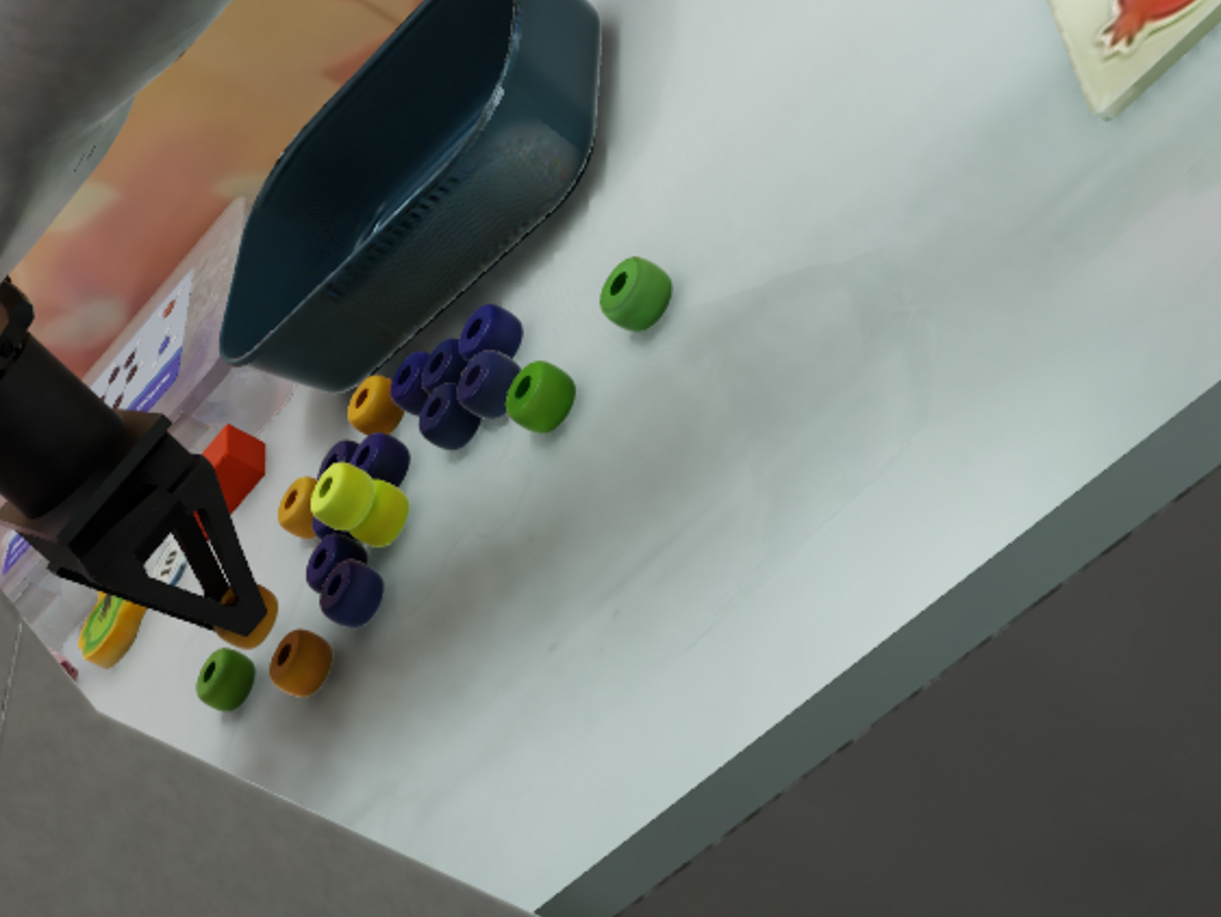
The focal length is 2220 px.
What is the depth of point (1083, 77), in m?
0.703
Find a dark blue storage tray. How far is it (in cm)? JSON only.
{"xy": [435, 103], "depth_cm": 113.7}
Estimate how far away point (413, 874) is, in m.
0.624
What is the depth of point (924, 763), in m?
0.695
